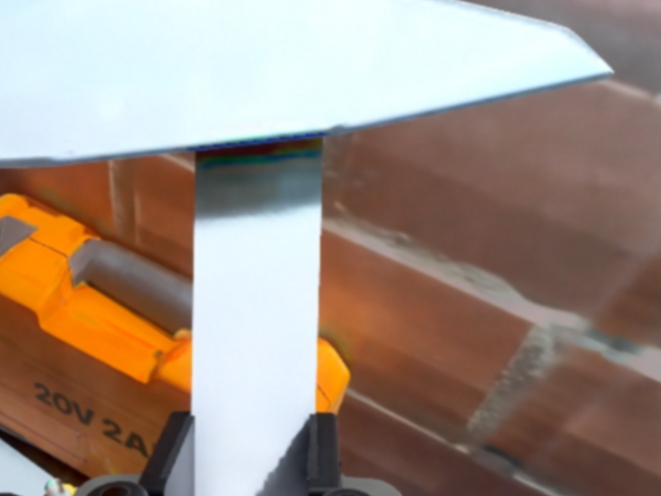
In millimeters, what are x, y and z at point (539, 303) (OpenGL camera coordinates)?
(122, -32, -365)

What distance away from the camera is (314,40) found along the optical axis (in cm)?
12.8

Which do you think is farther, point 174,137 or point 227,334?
point 227,334

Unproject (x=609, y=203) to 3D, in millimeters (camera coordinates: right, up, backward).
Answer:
(138, 22, -309)

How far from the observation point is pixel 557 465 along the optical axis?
0.449 meters

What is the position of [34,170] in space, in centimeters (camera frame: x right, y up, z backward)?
(-23.9, 6.3, -48.6)

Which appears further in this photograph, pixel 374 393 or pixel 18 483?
pixel 18 483

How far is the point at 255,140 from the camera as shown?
0.132 meters

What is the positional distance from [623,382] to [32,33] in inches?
14.49

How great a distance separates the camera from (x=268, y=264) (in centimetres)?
14.8

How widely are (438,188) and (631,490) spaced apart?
0.261 metres

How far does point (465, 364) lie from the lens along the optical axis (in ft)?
1.387

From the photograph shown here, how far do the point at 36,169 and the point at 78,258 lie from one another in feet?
0.300

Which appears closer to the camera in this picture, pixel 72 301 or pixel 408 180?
pixel 408 180

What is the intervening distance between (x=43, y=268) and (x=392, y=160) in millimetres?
270

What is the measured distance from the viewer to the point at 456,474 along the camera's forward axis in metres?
0.507

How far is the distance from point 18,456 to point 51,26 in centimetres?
57.4

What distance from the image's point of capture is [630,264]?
0.326m

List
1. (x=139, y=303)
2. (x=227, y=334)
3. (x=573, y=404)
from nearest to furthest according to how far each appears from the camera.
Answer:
(x=227, y=334), (x=573, y=404), (x=139, y=303)

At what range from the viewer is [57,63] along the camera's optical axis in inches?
4.94

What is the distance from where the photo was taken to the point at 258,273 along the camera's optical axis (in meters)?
0.148

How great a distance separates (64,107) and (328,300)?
0.323 m

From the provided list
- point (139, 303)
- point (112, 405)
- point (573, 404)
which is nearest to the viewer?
point (573, 404)
